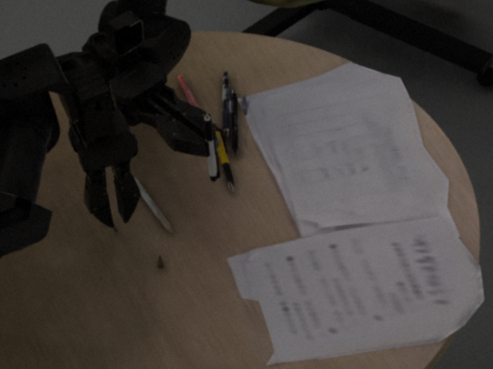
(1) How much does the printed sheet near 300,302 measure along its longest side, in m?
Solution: ~0.31 meters
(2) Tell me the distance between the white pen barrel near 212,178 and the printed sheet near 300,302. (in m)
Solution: ~0.22 meters
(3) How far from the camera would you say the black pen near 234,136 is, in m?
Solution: ~2.62 meters
